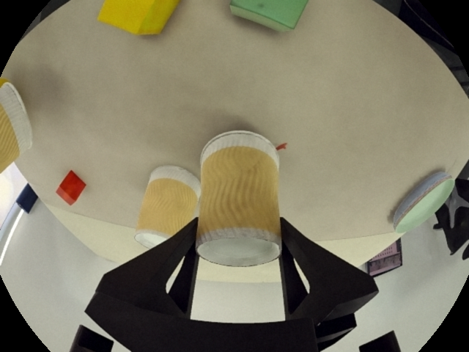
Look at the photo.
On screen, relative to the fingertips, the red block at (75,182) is higher.
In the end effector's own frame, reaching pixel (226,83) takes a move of 1.2 centimeters to the left, 8.9 centimeters up and 6.3 centimeters forward.
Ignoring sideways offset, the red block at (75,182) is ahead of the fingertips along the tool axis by 7.9 centimeters.
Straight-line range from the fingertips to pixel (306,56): 13.9 centimeters.
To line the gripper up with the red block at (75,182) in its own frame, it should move 26.8 centimeters to the left and 2.2 centimeters down.
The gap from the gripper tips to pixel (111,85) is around 17.1 centimeters.
